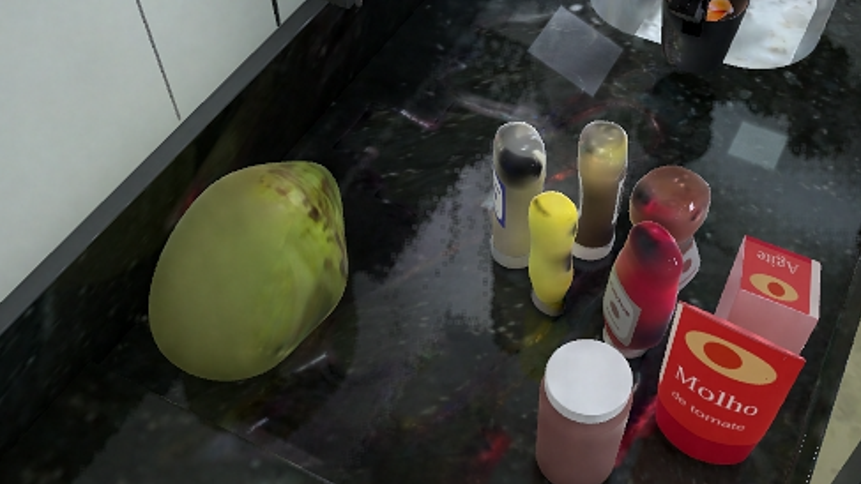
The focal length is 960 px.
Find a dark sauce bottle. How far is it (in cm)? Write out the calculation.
Location: (601, 204)
Edges: (578, 183), (623, 184)
Span in the image = √((623 − 578)² + (184 − 183)²) = 45 px
Actual span ≈ 4.1 cm
Distance from the camera = focal length × actual span / span in the image = 960 × 4.1 / 45 = 87.5 cm
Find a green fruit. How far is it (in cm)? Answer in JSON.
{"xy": [255, 267], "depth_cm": 78.9}
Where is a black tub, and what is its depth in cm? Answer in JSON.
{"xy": [723, 30], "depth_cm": 103.7}
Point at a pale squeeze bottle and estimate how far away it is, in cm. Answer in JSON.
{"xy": [511, 145], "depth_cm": 84.1}
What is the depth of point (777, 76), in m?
1.136
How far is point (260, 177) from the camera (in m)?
0.835
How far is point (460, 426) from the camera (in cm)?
84.3
